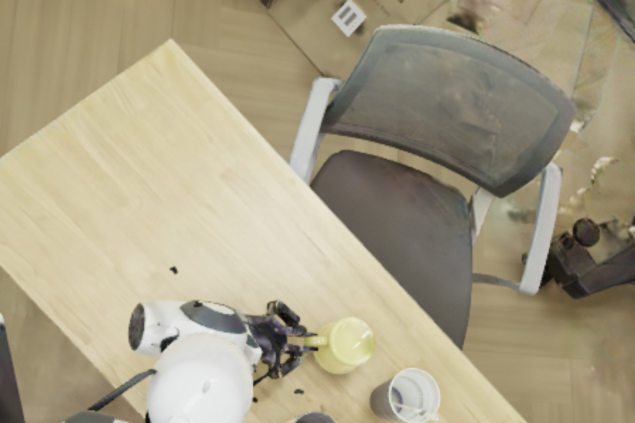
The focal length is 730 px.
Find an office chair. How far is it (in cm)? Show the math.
Position in the image: (430, 91)
Edges: (360, 56), (547, 258)
Size in pixels = sqrt((547 - 360)**2 + (258 - 56)**2) = 275 px
Real size ~ 57.3 cm
Depth = focal length * real size / size in pixels = 730 * 57.3 / 275 = 152.1 cm
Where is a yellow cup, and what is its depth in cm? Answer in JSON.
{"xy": [341, 350], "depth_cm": 124.0}
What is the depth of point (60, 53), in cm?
201.9
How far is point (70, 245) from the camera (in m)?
1.242
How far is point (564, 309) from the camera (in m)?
2.274
